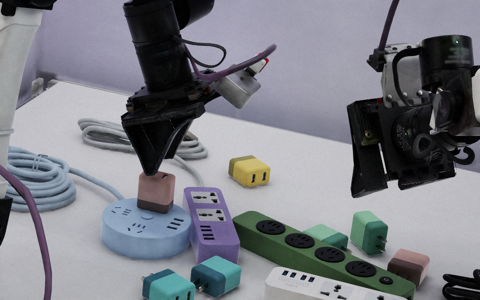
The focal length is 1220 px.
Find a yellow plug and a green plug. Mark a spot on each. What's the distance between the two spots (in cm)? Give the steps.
Yellow plug: pixel (251, 172), depth ≈ 165.8 cm
Green plug: pixel (361, 233), depth ≈ 152.1 cm
Gap in the image plane ≈ 15.6 cm
Depth gap = 165.8 - 152.1 = 13.7 cm
Distance = √(gap in the image plane² + depth gap²) = √(15.6² + 13.7²) = 20.8 cm
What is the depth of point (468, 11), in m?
1.771
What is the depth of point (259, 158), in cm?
176.8
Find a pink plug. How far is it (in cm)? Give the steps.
Position in the image: (153, 190)
Edge pixels: (137, 190), (174, 193)
Size in pixels = √((174 - 137)² + (193 - 190)²) = 37 px
True size ≈ 4.5 cm
Depth = focal length · true size / size in pixels = 1220 · 4.5 / 37 = 148.4 cm
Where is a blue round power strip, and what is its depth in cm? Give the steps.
Position in the image: (118, 236)
Edge pixels: (101, 225), (190, 233)
Size in pixels = √((190 - 101)² + (233 - 225)²) = 89 px
True size ≈ 10.7 cm
Depth = focal length · true size / size in pixels = 1220 · 10.7 / 89 = 146.7 cm
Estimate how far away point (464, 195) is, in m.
1.723
